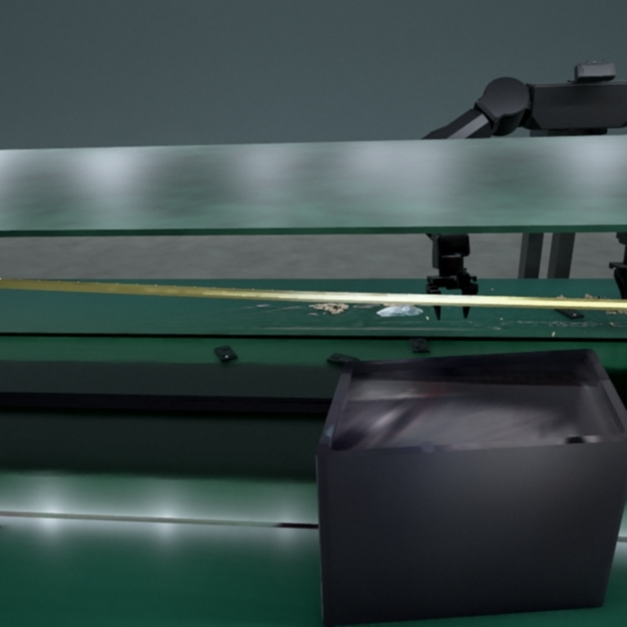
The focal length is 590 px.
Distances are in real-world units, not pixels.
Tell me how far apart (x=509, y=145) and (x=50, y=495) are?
1.040 metres

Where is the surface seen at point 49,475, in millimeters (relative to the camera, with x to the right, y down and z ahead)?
(-447, 274, 994)

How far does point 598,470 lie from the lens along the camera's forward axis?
0.625m

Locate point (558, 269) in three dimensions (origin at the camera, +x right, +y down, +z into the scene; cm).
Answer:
(77.3, -13.8, 185.6)

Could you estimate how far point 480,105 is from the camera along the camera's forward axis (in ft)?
5.133

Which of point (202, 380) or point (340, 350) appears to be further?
point (340, 350)

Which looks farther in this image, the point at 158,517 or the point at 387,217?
the point at 158,517

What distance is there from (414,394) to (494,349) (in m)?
0.697

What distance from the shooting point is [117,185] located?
2.935 feet

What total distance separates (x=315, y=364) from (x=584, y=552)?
74.2 cm

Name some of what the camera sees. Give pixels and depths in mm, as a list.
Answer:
- dark grey box (437, 473): 616 mm

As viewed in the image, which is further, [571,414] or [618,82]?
[618,82]

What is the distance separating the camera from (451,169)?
926 millimetres

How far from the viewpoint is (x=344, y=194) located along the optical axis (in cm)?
77.6

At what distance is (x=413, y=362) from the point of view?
787 millimetres

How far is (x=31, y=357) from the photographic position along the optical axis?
4.634 ft

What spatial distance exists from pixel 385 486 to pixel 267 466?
0.415 m

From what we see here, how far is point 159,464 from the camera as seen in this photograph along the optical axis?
1.012 metres
